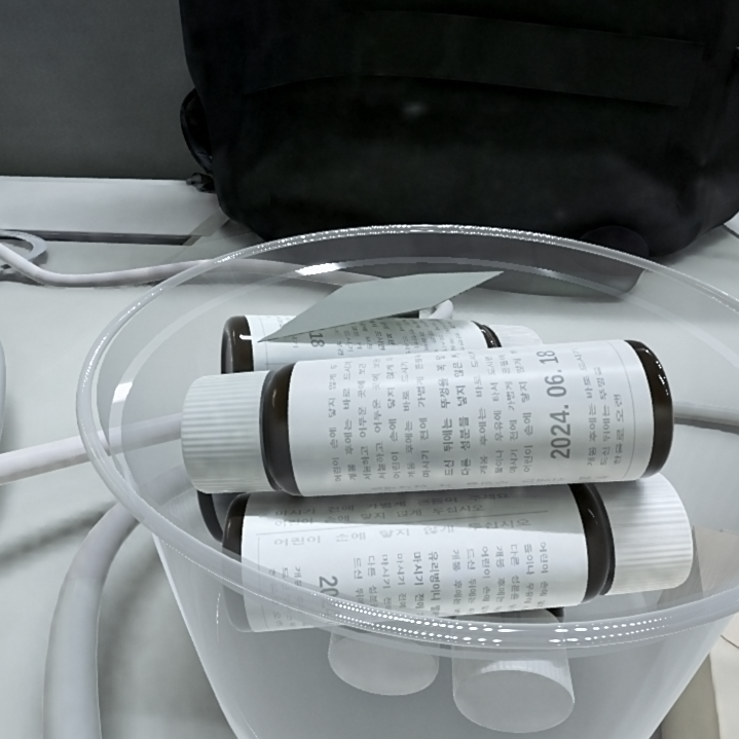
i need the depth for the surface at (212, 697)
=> Around 111 mm.
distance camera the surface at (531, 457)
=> Around 84 mm.
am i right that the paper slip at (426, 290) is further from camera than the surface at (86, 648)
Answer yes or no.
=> Yes.
